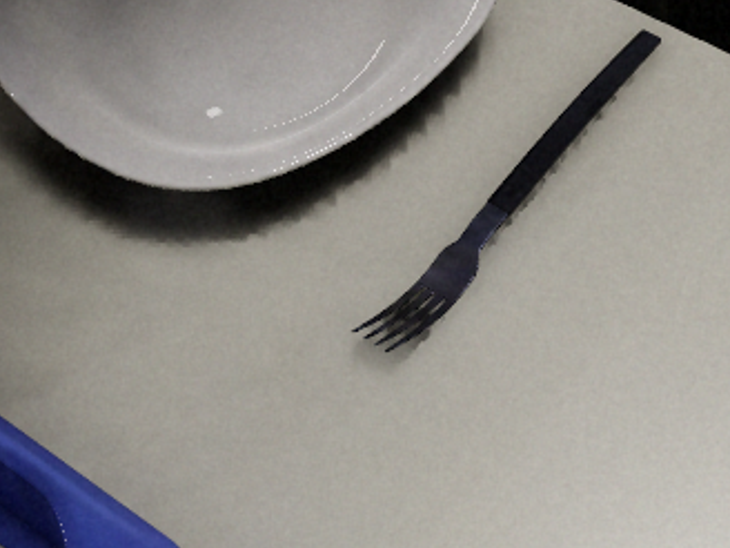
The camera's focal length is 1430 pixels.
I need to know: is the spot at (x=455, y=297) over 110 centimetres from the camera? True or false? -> false
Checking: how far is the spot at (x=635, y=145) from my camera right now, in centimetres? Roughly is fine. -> 58
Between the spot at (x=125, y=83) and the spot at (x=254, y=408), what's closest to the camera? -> spot at (x=254, y=408)
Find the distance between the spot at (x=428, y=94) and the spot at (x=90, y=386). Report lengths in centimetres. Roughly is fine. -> 19
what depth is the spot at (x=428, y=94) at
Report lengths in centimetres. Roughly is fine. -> 61
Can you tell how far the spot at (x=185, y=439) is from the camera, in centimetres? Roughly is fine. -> 53
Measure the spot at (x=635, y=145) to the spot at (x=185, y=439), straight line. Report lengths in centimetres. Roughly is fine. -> 22
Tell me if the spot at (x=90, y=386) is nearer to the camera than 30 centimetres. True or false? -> false
